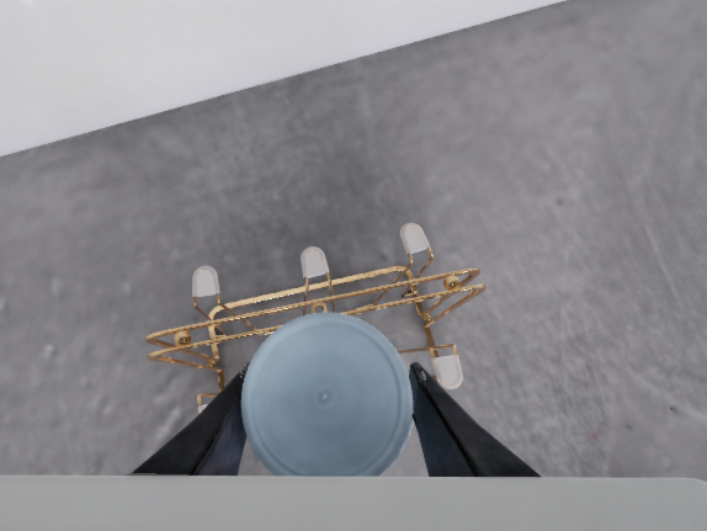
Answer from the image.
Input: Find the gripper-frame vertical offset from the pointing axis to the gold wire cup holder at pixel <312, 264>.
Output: Down 0.7 inches.
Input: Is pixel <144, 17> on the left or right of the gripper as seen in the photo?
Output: Left.
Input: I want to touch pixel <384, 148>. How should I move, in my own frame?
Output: Right 2.9 inches, up 1.2 inches, forward 14.9 inches.
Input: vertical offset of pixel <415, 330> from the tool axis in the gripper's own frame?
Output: Down 5.4 inches.
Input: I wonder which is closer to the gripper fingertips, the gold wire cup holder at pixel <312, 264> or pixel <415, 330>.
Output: The gold wire cup holder.
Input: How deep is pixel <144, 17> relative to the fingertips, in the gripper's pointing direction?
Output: Approximately 13.3 inches.
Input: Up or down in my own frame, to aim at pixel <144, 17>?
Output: Up.
